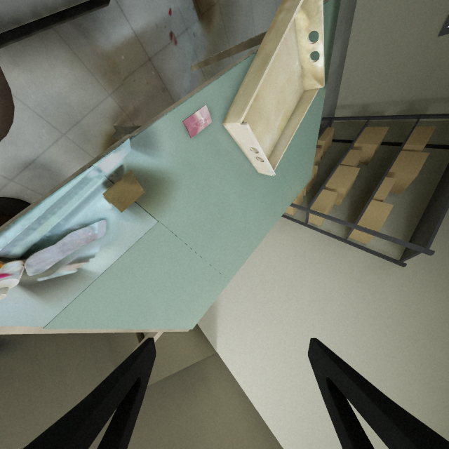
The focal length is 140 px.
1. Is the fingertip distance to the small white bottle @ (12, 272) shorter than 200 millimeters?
no
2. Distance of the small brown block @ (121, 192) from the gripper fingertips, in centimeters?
28.7 centimeters
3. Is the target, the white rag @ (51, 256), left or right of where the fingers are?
left
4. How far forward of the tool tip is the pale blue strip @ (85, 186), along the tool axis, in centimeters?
16.6 centimeters
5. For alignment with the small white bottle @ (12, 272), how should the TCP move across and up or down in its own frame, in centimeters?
left by 28.1 centimeters, down by 1.8 centimeters
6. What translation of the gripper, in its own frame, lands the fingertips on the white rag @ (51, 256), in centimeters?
left by 26.7 centimeters, down by 1.2 centimeters, forward by 13.5 centimeters
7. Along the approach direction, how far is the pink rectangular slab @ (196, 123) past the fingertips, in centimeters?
27.1 centimeters
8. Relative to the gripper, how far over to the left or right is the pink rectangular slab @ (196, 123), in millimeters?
left by 61 millimeters
